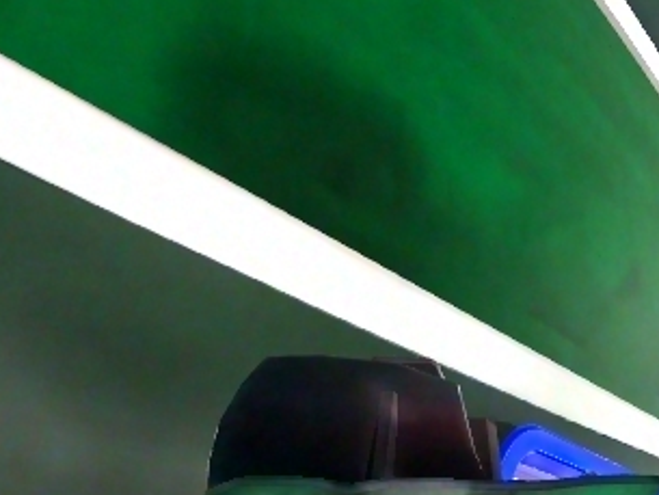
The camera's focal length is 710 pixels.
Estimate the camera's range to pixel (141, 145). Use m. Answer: It's about 0.312m away.
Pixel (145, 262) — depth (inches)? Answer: I'd say 12.3in.
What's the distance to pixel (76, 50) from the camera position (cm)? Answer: 30.0cm from the camera.
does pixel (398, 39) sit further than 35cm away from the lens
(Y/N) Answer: Y
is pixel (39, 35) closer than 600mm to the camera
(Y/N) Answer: Y
